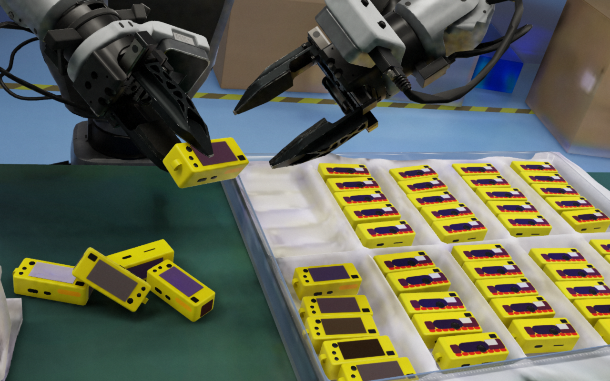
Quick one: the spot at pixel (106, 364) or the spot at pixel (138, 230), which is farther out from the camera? spot at pixel (138, 230)
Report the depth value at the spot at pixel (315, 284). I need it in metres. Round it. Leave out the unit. 0.60
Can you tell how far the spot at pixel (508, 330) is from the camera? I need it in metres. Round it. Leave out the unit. 0.61
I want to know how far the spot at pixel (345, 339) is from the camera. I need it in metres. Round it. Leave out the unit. 0.55
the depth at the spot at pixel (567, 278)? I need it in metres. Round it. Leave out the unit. 0.68
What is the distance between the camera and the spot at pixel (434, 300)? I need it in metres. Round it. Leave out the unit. 0.61
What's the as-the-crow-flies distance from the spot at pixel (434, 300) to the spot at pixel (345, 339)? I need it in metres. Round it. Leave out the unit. 0.11
